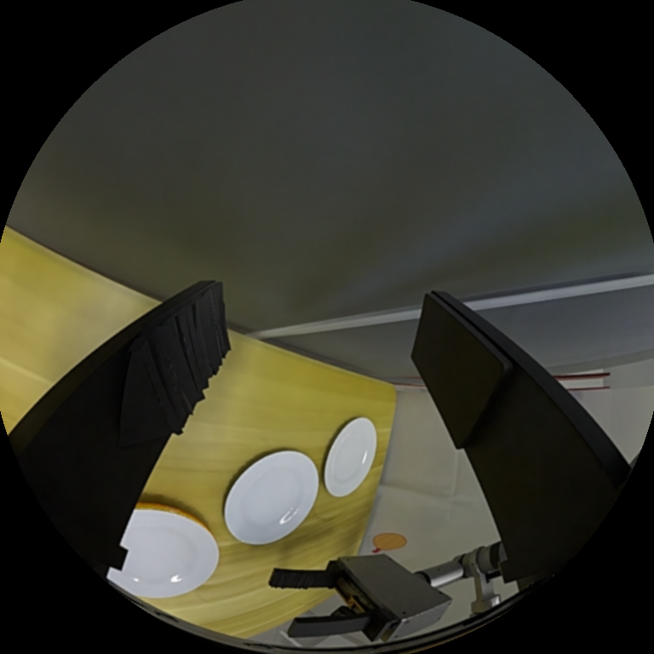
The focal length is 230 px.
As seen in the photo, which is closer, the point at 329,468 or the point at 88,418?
the point at 88,418

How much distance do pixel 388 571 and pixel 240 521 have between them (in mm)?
200

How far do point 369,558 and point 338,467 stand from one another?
16.0 centimetres

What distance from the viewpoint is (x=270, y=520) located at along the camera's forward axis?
0.723ft

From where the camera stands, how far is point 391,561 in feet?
0.649

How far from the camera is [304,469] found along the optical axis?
0.264 meters

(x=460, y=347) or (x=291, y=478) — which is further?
(x=291, y=478)

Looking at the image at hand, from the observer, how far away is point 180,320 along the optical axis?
50mm

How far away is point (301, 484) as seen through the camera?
10.34 inches

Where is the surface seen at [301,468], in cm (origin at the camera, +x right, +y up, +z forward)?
(-3.4, -18.3, 26.1)

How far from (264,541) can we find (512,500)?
1.041 feet

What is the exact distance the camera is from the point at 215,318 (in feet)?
0.235

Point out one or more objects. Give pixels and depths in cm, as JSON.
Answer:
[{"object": "white plate", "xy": [276, 510], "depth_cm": 23.0}]

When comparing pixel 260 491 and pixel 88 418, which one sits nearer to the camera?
pixel 88 418

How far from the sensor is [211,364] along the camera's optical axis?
0.070m

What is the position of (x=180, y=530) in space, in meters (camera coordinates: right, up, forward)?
(-0.137, -0.190, 0.126)

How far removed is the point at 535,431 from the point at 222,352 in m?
0.092

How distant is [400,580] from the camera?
14.9 centimetres
